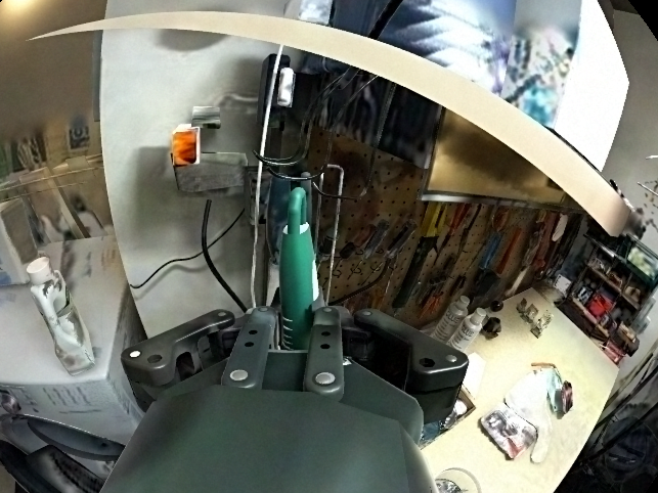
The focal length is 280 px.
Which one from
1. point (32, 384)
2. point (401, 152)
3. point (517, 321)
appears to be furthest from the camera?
point (517, 321)

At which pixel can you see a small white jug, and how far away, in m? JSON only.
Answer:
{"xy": [42, 275], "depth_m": 0.307}

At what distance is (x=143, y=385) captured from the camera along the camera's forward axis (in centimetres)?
7.7

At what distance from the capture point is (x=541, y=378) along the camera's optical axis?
575mm

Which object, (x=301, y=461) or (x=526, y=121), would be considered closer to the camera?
(x=301, y=461)

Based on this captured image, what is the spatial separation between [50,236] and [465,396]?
1519mm

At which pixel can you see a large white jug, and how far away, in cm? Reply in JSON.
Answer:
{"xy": [4, 245], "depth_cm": 42.5}

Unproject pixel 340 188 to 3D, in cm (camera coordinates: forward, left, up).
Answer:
(20.2, -0.8, 4.2)

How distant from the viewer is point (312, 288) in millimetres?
144

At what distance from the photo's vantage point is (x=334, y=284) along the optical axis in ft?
1.728

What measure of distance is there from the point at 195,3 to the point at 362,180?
1.171ft

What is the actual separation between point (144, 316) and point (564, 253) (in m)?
1.613

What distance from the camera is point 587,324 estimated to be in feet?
2.822

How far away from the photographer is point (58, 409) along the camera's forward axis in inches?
13.43

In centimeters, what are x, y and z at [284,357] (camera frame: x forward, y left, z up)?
(9.5, 1.6, -4.0)

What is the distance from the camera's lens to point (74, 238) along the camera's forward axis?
2.618ft

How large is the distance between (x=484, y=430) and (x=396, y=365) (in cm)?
62.3

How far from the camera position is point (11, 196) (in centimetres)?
55.2

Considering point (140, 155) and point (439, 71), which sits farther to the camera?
point (140, 155)
